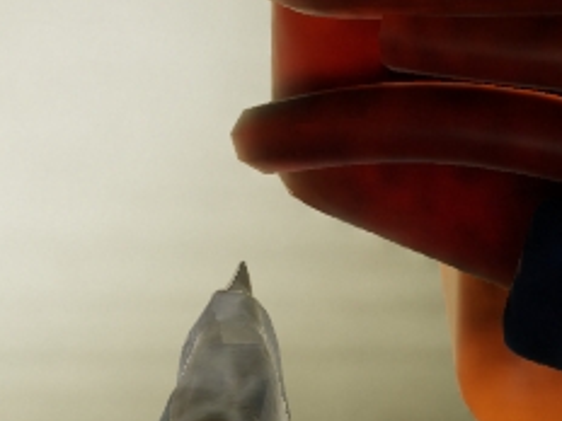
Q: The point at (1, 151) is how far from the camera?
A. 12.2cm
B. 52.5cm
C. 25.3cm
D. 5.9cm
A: C.
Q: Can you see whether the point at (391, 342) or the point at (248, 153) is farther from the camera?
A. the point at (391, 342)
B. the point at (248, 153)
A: A.
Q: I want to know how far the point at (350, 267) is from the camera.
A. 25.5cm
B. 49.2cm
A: A.
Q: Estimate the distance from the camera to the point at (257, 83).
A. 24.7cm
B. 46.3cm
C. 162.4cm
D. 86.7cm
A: A.
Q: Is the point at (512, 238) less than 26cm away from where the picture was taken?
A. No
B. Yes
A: B.
